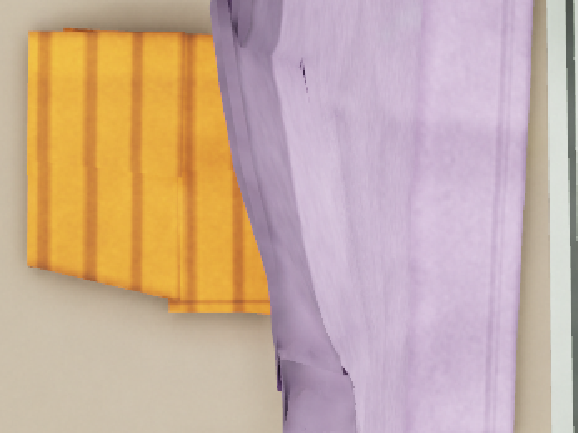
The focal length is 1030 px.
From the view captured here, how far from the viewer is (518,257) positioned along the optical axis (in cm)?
57.8

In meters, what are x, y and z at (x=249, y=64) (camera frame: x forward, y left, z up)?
(0.208, 0.008, 0.030)

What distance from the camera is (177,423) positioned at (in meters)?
0.578

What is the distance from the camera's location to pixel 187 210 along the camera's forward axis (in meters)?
0.566

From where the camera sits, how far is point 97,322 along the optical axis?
0.581m

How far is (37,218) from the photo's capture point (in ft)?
1.863

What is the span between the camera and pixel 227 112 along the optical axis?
0.195m

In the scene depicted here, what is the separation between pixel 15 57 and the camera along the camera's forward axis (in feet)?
1.935

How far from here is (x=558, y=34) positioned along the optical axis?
2.358 feet

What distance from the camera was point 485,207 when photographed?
57.1 cm

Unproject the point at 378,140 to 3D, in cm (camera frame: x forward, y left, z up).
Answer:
(46.8, -4.1, 3.4)
